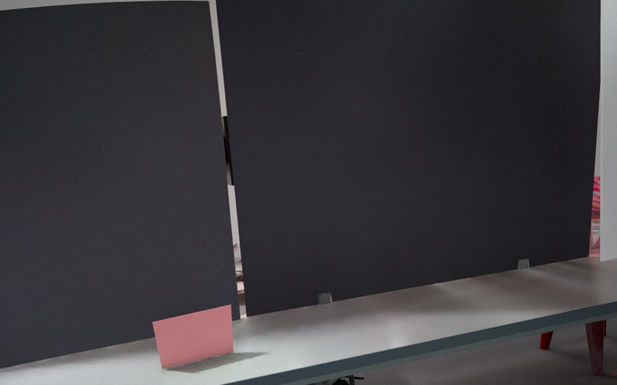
(1) Is pixel (358, 270) nearer to the point the photo was taken from than the pink card located at (195, 334)?
Solution: no
(2) Depth reading at the dark red furniture leg located at (596, 338)?
Solution: roughly 2.237 metres
(3) In this picture, how far from the camera is pixel (49, 68)?
Solution: roughly 0.956 metres
(4) Is pixel (590, 123) more in the foreground than pixel (87, 119)?
Solution: no
(5) distance from camera to pixel (449, 82)?
Solution: roughly 1.026 metres
(6) I'd like the distance from the camera to pixel (303, 198).
Solution: roughly 1.014 metres
(7) Tell me how far into the scene pixel (516, 143) sits, measured from the camera.
Solution: roughly 1.091 metres
(8) Let me check the distance from the pink card located at (195, 334) to the dark red furniture leg located at (596, 338).
Solution: roughly 1.989 metres
